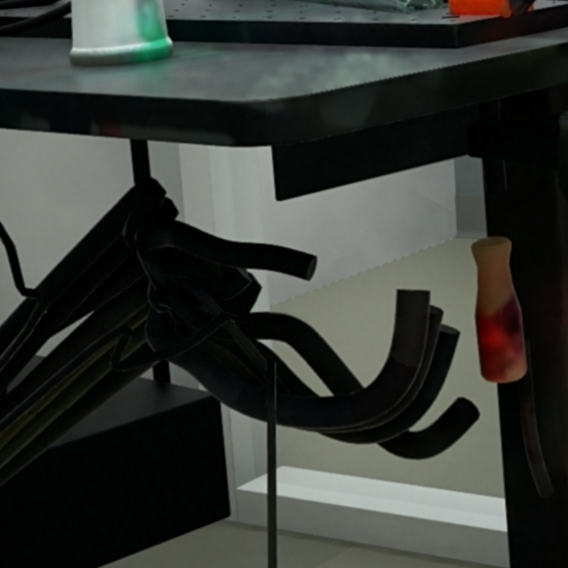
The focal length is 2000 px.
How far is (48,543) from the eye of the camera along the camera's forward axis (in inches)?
61.56

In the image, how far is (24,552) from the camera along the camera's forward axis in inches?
60.96

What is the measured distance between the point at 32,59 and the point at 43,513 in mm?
604

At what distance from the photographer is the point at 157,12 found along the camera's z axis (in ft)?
3.214

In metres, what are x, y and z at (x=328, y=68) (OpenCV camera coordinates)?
(0.020, -0.096, 0.886)

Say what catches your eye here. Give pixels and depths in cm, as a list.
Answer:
- white tapered cylinder [104, 5]: 96.5 cm

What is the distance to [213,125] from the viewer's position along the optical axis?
0.811m

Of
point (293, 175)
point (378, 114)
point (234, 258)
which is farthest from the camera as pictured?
point (234, 258)

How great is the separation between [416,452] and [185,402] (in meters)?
0.601

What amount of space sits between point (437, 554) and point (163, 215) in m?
1.584

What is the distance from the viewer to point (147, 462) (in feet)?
5.334

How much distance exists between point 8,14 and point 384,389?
1.157ft

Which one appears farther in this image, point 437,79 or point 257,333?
point 257,333

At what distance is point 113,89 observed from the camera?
2.867ft

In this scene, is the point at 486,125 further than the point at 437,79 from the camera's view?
Yes

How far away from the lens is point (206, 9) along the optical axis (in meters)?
1.104

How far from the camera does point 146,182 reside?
1.034 m

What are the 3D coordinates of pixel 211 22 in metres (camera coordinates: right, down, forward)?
(-0.038, -0.136, 1.038)
